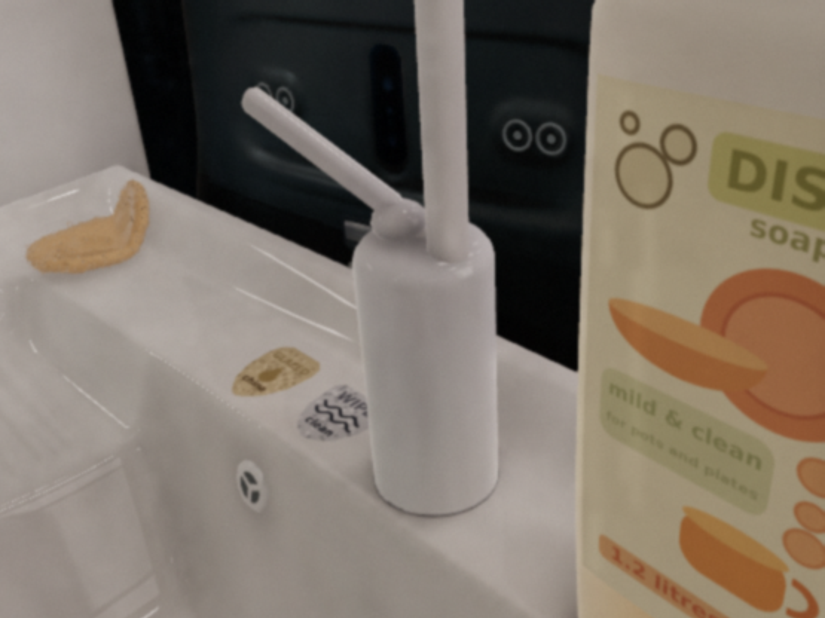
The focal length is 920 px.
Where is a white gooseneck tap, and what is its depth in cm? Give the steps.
Position in the image: (411, 326)
Endpoints: (364, 377), (496, 367)
Apparent span = sqrt((496 - 364)**2 + (377 - 367)**2) = 132 px
Real span ~ 5.3 cm
Distance from the camera = focal length * real span / apparent span = 920 * 5.3 / 132 = 36.9 cm
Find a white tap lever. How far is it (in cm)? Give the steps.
Position in the image: (393, 228)
Endpoints: (242, 107), (418, 235)
Apparent span = sqrt((418 - 242)**2 + (235 - 107)**2) = 218 px
Real span ~ 8.7 cm
Distance from the camera = focal length * real span / apparent span = 920 * 8.7 / 218 = 36.7 cm
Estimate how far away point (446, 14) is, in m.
0.28
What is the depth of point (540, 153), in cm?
59.1
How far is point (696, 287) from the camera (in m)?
0.21
